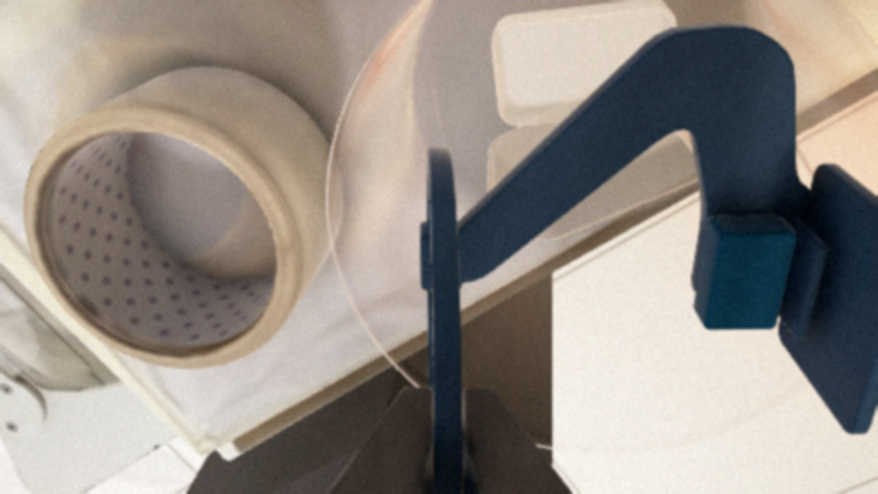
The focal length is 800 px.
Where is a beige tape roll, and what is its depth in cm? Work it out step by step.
Location: (91, 280)
Endpoints: (126, 92), (255, 351)
Span in the image = sqrt((255 - 126)**2 + (351 - 92)**2) = 289 px
Physical span ~ 9.0 cm
Depth = focal length * physical span / span in the image = 800 * 9.0 / 289 = 24.9 cm
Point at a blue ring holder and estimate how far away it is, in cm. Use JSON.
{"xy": [700, 90], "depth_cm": 13.6}
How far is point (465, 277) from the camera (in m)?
0.151
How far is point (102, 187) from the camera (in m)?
0.282
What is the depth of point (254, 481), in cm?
38.3
